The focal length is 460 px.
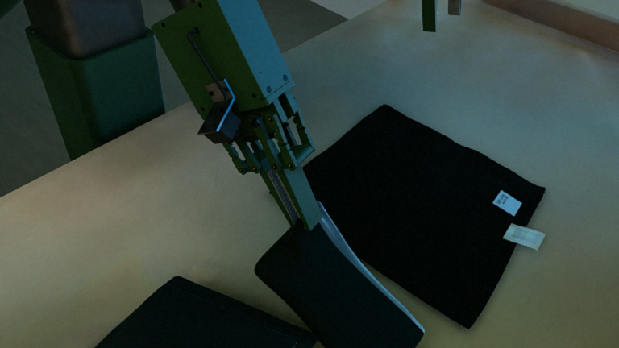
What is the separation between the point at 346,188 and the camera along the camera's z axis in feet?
2.258

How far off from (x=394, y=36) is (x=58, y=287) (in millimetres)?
846

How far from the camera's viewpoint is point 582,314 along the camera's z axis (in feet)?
1.894

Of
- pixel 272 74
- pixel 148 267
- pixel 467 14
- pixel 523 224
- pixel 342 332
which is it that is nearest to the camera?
pixel 272 74

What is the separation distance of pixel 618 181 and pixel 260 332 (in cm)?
66.8

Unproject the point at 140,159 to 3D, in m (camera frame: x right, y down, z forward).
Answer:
(-0.254, -0.022, 0.697)

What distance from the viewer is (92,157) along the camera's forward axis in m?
0.689

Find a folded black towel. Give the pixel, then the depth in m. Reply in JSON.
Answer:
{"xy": [313, 263], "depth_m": 0.464}

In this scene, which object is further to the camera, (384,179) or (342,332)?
(384,179)

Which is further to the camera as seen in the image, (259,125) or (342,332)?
(342,332)

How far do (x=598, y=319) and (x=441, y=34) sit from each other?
73.2 cm

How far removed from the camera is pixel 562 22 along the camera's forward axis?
3.817ft

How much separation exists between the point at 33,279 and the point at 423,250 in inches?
18.88

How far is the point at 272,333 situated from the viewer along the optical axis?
1.404 ft

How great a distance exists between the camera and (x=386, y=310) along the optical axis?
18.47 inches

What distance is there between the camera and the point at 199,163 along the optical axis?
0.703 meters

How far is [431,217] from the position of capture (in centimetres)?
66.1

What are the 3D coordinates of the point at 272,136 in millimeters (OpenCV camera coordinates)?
(-33, -33, 407)
